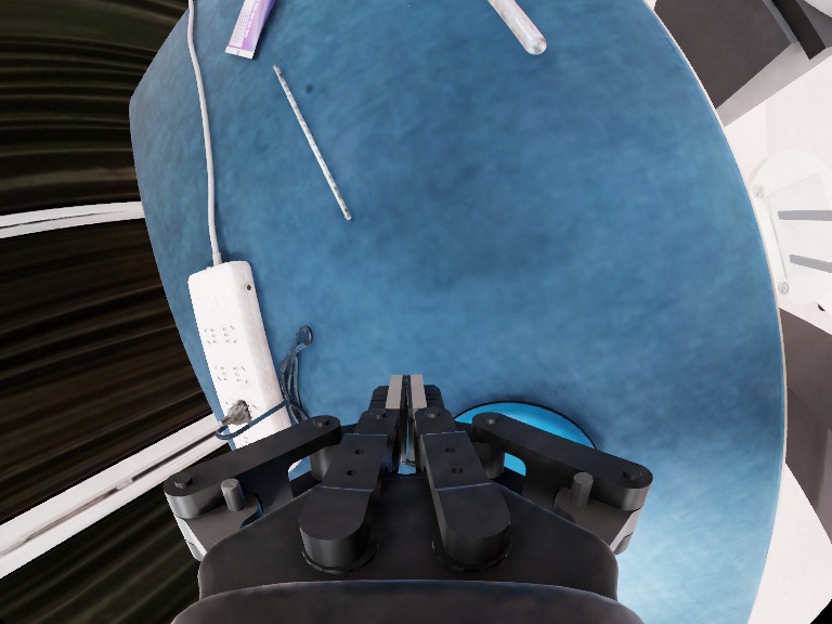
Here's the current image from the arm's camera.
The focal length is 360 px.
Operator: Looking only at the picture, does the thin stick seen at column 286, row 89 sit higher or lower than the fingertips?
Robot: The thin stick seen at column 286, row 89 is higher in the picture.
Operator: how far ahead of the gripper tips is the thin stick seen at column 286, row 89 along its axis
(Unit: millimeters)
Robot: Still 155 mm.
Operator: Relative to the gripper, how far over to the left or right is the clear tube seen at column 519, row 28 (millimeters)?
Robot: Best guess: 70 mm to the right.
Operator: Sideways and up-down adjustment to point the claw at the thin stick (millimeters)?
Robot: Shift 107 mm to the left and 211 mm up.
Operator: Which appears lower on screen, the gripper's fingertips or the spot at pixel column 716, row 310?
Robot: The gripper's fingertips are lower in the camera image.
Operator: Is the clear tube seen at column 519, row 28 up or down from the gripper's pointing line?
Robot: In gripper coordinates, pointing straight at the clear tube seen at column 519, row 28 requires the gripper to move up.
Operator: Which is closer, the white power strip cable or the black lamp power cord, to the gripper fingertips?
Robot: The black lamp power cord.
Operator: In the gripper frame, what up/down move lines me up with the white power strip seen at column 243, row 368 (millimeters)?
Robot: The up/down move of the end effector in its own frame that lines it up with the white power strip seen at column 243, row 368 is 50 mm down.
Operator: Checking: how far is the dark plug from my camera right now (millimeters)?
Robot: Its depth is about 331 mm.
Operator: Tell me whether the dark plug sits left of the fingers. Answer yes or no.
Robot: yes
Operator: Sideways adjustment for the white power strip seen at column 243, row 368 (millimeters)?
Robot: My estimate is 164 mm to the left.
